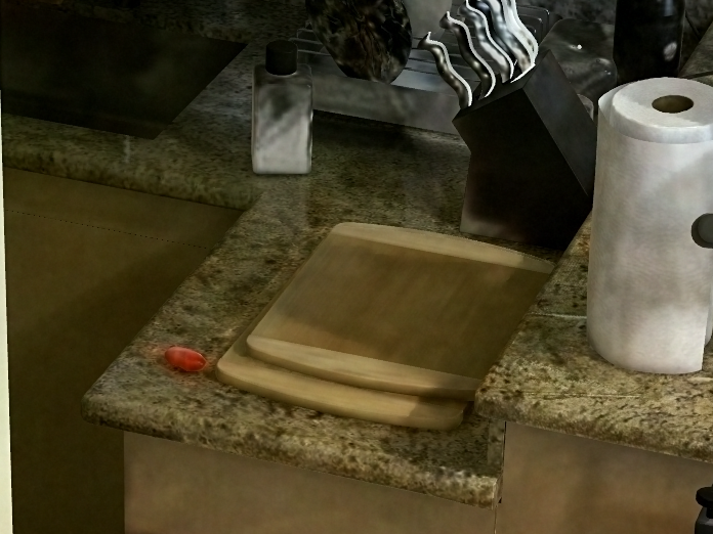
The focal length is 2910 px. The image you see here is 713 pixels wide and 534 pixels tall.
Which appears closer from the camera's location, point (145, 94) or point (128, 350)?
point (128, 350)

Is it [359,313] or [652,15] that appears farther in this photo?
[652,15]

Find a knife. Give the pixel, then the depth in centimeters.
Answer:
[496, 56], 365.4 centimeters

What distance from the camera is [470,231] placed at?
371.9cm

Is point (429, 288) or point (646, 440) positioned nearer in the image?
point (646, 440)

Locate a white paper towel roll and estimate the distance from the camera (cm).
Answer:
(647,227), 311.0 cm

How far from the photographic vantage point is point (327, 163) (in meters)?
3.90

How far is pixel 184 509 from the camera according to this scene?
11.115ft

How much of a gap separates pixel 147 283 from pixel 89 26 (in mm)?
567

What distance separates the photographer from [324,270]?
3554mm

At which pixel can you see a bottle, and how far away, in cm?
(290, 116), 382.1 cm

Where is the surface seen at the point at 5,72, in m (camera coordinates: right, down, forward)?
(-0.538, -0.299, 4.460)

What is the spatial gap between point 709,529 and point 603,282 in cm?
79.2

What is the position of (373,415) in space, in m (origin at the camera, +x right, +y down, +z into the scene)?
(0.019, 0.169, 3.294)

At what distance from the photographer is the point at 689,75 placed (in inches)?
152.94

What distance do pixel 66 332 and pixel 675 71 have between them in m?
0.92

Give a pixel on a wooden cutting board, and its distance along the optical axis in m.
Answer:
[300, 396], 3.316 m

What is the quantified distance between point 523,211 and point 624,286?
54.0 cm

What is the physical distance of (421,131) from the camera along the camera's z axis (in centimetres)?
399.4

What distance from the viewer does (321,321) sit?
3.44 m

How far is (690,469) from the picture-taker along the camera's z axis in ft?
10.28
